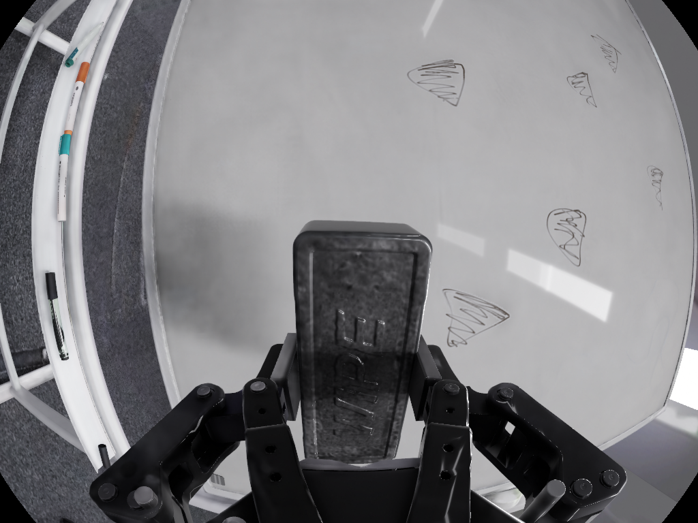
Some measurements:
From where the camera stands, is the white marker at pixel column 61, row 190 or the black whiteboard eraser at pixel column 366, row 396 closer?
the black whiteboard eraser
Identify whichever of pixel column 298, row 176 and pixel column 165, row 408 lies farther from the camera.
pixel column 165, row 408
From this vantage point, how far off is pixel column 544, row 58?
0.229 metres
How distant is the black whiteboard eraser at pixel column 366, row 396 from the white marker at pixel column 61, row 190?
0.495 metres
I want to know how far pixel column 512, row 14 is from the camera.
0.225 metres
